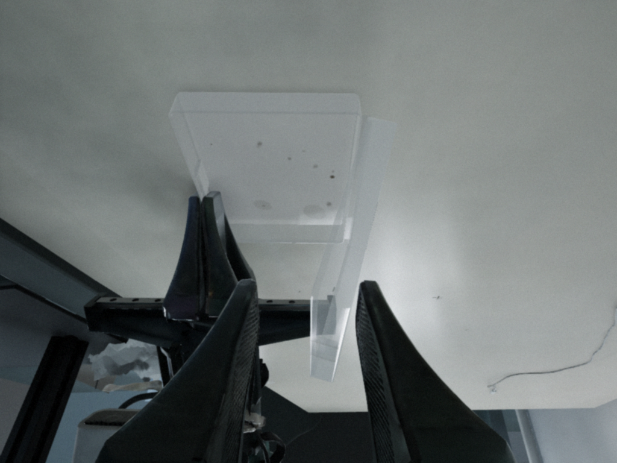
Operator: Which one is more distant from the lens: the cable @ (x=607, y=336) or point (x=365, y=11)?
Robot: The cable @ (x=607, y=336) is deeper.
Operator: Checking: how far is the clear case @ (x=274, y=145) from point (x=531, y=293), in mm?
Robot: Around 299 millimetres.
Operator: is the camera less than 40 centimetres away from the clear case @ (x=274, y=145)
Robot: yes
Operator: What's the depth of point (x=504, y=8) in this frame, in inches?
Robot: Somewhere near 5.5 inches.
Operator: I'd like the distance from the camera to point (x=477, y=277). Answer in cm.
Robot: I'd say 32.4 centimetres.
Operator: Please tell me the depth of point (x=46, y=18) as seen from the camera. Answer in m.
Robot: About 0.147 metres.
